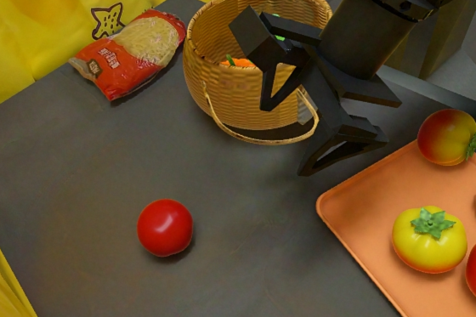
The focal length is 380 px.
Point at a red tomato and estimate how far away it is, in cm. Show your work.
Pixel: (159, 218)
Edge pixels: (164, 198), (164, 256)
Size in pixels = 256 - 198 = 58 px
Physical size: about 7.0 cm
Distance = focal length * physical size / size in pixels = 380 * 7.0 / 58 = 45.9 cm
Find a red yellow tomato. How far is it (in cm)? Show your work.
Pixel: (441, 135)
Edge pixels: (439, 164), (458, 109)
Size in pixels = sqrt((458 - 439)^2 + (164 - 109)^2) = 58 px
Physical size: about 7.1 cm
Distance = focal length * physical size / size in pixels = 380 * 7.1 / 58 = 46.5 cm
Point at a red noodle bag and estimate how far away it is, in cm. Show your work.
Pixel: (133, 69)
Edge pixels: (91, 80), (185, 23)
Size in pixels = sqrt((185 - 91)^2 + (80 - 23)^2) = 110 px
Physical size: about 21.7 cm
Distance = focal length * physical size / size in pixels = 380 * 21.7 / 110 = 75.0 cm
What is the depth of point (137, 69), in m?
0.69
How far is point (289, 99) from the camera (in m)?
0.50
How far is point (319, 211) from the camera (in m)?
0.48
